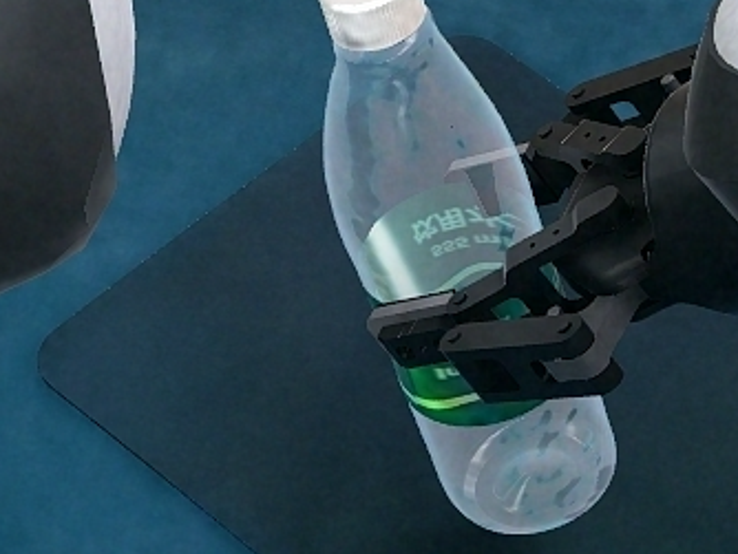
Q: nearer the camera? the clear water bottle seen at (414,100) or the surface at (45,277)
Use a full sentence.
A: Between the clear water bottle seen at (414,100) and the surface at (45,277), the one closer to the camera is the clear water bottle seen at (414,100).
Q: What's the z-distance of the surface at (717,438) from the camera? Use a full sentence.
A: The camera sees the surface at (717,438) at a depth of 1.22 m.
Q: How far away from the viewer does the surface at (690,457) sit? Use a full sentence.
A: From the lens, the surface at (690,457) is about 1.22 m away.
